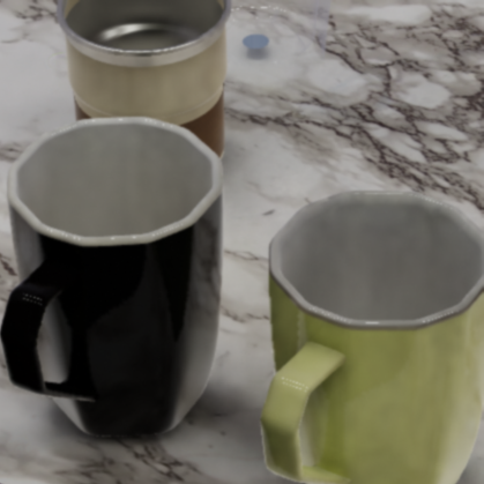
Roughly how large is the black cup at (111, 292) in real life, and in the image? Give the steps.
Actual size ≈ 12.9 cm
Endpoints: (105, 436), (119, 117)
Size in pixels = sqrt((119 - 105)^2 + (436 - 117)^2) = 319 px
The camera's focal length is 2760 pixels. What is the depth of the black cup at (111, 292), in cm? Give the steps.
Distance = focal length * actual size / size in pixels = 2760 * 12.9 / 319 = 111.6 cm
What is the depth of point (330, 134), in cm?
129.1
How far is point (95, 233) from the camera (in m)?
1.14
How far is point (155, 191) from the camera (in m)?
1.12
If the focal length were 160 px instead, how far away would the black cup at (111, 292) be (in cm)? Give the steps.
Distance = focal length * actual size / size in pixels = 160 * 12.9 / 319 = 6.5 cm
